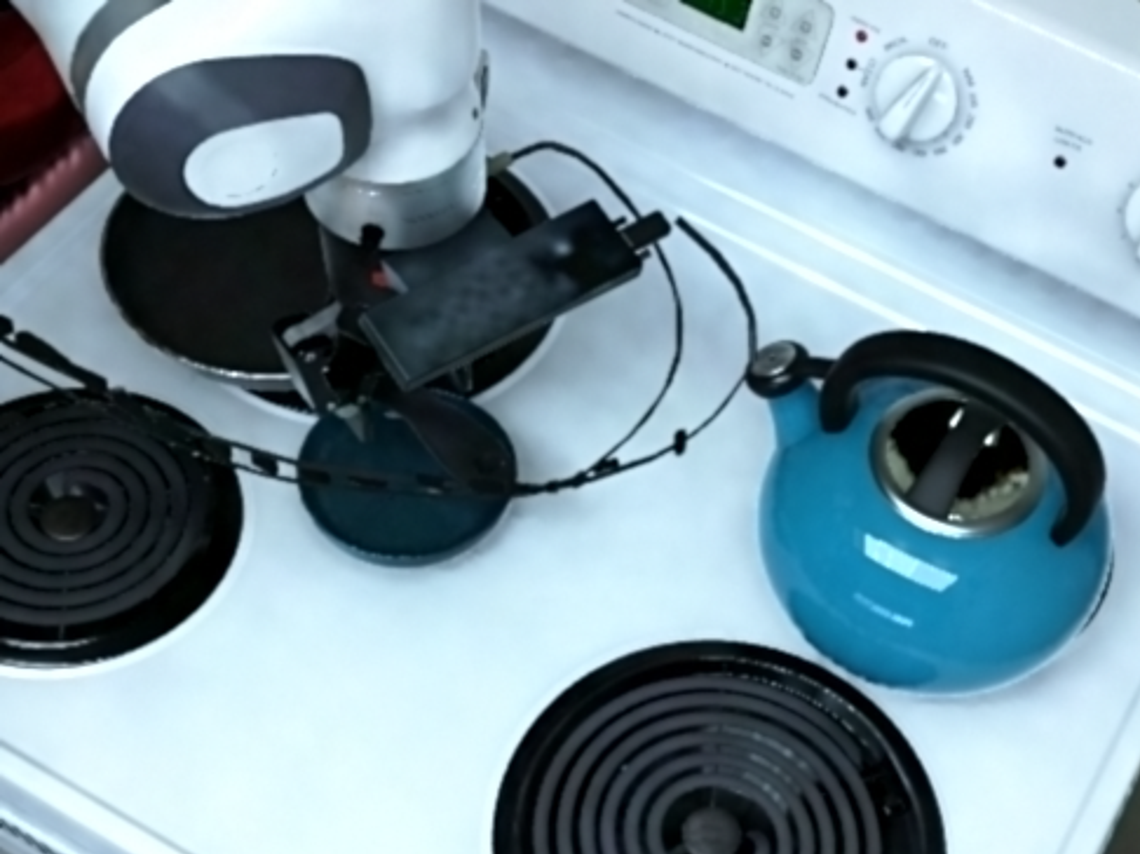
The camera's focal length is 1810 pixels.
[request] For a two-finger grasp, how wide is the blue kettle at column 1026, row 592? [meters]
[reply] 0.194 m.
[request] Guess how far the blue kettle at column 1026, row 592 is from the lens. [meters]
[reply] 0.962 m.
